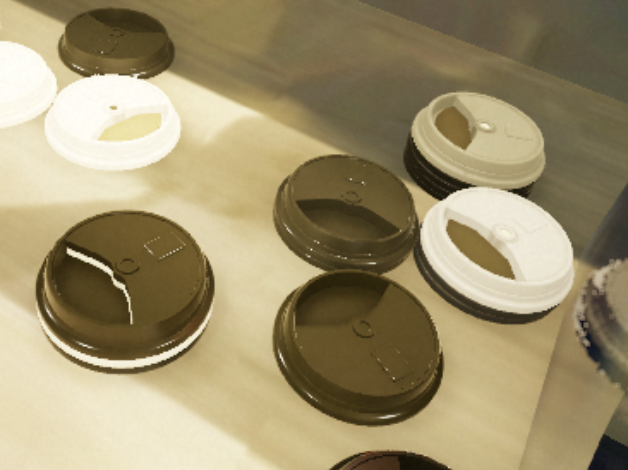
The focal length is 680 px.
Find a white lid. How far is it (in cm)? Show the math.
Location: (126, 131)
Edge pixels: (45, 122), (179, 122)
Size in the image = 179 - 45 = 134 px
Real size ~ 9.2 cm
Distance = focal length * real size / size in the image = 680 * 9.2 / 134 = 46.7 cm
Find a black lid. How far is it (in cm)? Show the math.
Location: (352, 338)
Edge pixels: (279, 307), (438, 387)
Size in the image = sqrt((438 - 279)**2 + (387 - 307)**2) = 178 px
Real size ~ 9.2 cm
Distance = focal length * real size / size in the image = 680 * 9.2 / 178 = 35.1 cm
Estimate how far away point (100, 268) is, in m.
0.362
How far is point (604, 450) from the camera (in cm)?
23.1
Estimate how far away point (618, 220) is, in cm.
38.2
